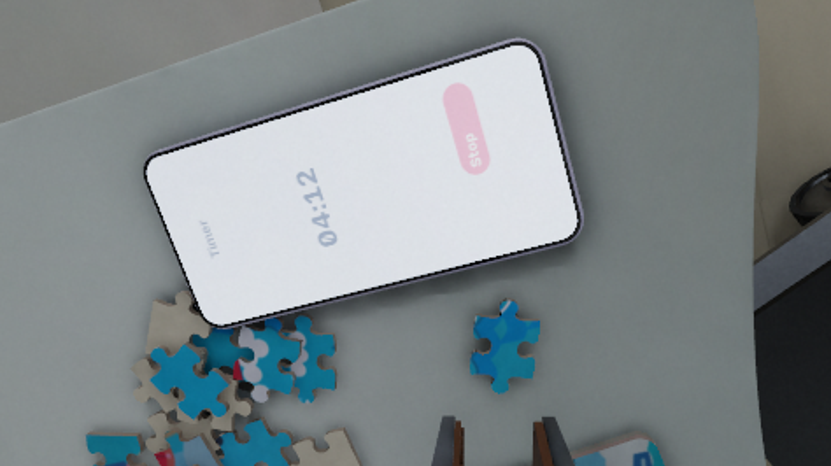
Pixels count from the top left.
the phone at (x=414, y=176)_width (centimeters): 8.0
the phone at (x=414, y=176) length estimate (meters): 0.168
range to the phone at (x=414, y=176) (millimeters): 166
